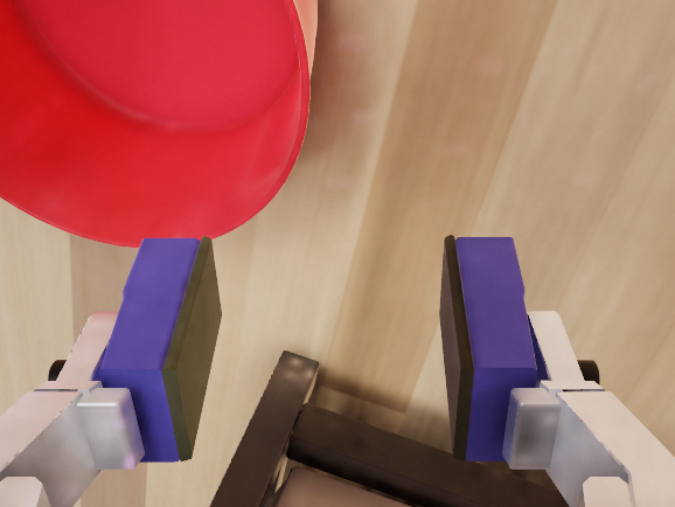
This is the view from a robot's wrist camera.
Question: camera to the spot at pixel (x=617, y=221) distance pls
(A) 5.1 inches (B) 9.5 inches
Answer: B

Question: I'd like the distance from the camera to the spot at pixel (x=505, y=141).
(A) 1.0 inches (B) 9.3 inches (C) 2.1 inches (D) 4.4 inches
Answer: B

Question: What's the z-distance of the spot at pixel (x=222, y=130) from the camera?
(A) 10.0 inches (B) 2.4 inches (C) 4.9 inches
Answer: A

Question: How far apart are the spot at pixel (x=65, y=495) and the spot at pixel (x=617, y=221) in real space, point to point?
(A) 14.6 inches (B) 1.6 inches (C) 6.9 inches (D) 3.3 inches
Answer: C

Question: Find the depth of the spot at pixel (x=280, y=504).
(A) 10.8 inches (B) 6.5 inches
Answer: A

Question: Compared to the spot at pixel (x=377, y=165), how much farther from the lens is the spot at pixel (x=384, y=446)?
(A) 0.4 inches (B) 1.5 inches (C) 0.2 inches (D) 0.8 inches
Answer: B

